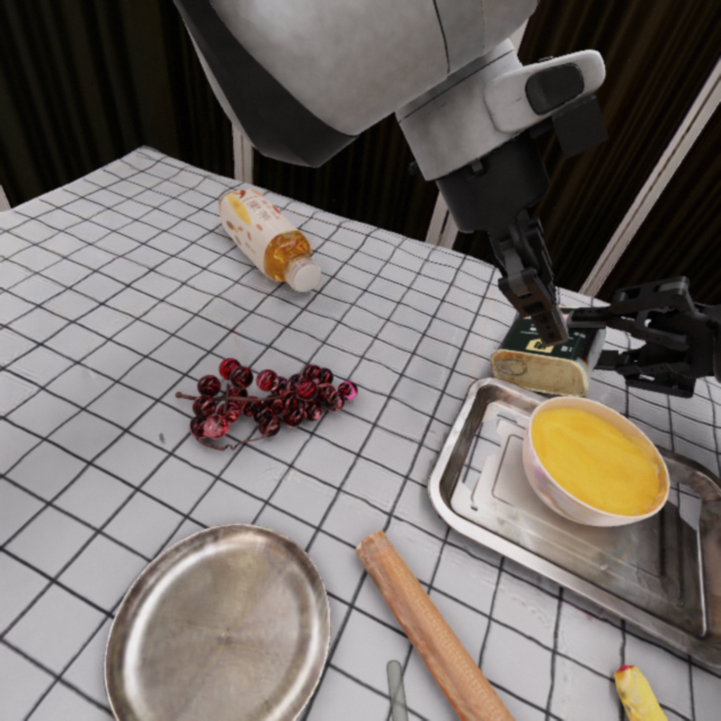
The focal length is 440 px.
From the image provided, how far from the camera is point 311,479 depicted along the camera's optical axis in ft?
1.245

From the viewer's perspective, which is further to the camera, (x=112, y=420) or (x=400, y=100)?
(x=112, y=420)

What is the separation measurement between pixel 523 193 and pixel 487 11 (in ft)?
0.426

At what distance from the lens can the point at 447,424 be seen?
44.1 cm

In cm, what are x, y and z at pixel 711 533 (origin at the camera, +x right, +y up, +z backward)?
(30.7, -15.1, -38.7)

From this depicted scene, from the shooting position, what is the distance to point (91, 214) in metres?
0.605

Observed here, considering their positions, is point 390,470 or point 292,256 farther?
point 292,256

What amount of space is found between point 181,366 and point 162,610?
0.223m

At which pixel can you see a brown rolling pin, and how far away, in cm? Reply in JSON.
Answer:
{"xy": [462, 688], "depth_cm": 27.3}

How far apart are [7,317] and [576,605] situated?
1.937ft

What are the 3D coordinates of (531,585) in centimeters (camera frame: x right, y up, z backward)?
(13.3, -17.5, -34.4)

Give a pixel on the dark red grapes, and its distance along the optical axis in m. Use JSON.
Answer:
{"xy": [316, 389], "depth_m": 0.405}

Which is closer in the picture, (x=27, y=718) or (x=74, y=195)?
(x=27, y=718)

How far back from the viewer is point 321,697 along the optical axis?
278 millimetres

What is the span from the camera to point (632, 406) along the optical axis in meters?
0.493

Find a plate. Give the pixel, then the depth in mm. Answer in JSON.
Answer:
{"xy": [232, 640], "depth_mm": 291}

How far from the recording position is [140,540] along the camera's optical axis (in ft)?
1.073

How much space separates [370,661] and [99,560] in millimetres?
201

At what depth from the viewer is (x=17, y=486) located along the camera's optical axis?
34.2cm

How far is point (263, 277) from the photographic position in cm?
56.2
